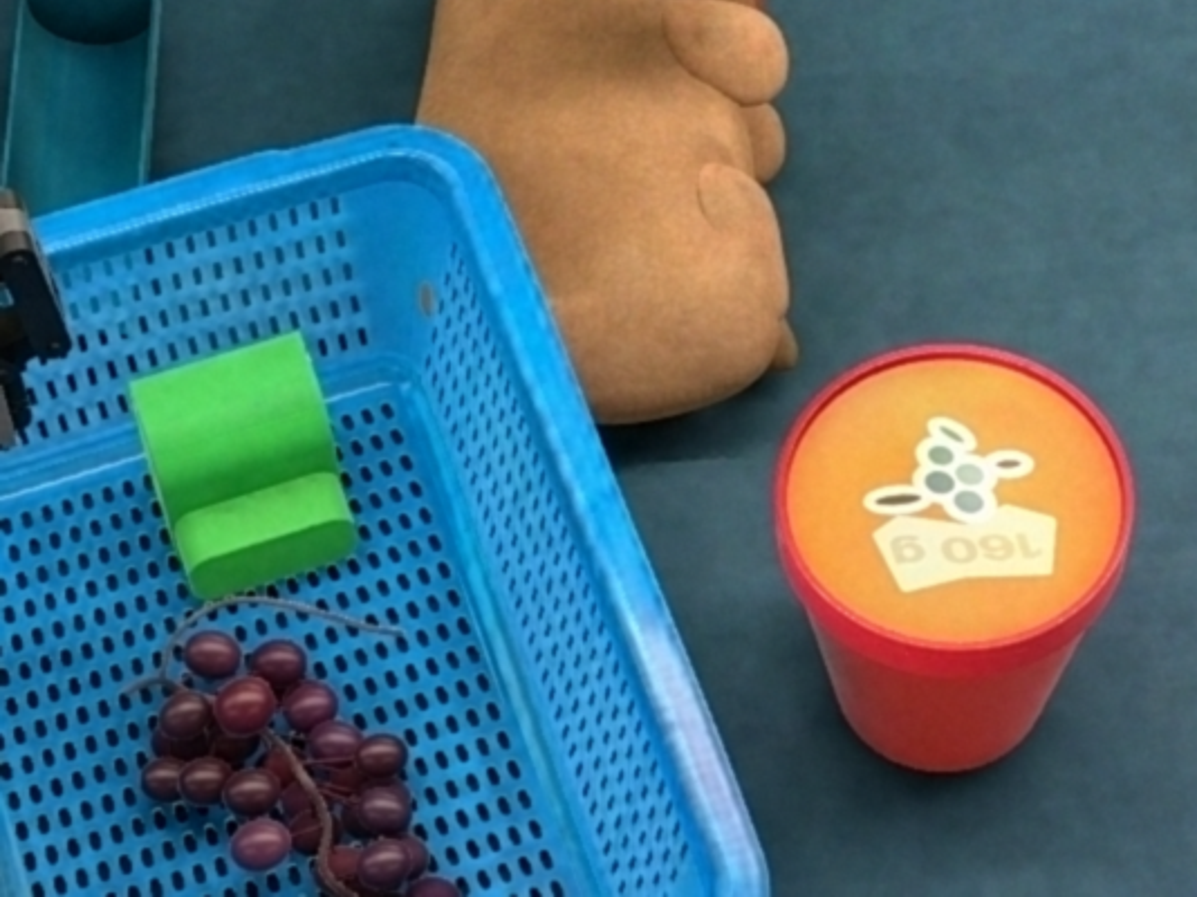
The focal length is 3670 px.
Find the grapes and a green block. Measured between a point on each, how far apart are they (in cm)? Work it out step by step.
Grapes: at (182, 720), depth ≈ 122.8 cm
Green block: at (276, 451), depth ≈ 127.4 cm
Gap in the image plane ≈ 9.0 cm
Depth gap = 127.4 - 122.8 = 4.6 cm
Distance = √(gap in the image plane² + depth gap²) = √(9.0² + 4.6²) = 10.1 cm
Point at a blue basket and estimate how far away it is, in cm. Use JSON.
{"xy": [424, 220], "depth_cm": 130.2}
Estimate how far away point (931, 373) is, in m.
1.21
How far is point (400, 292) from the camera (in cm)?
132.8
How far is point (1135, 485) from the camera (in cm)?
132.5
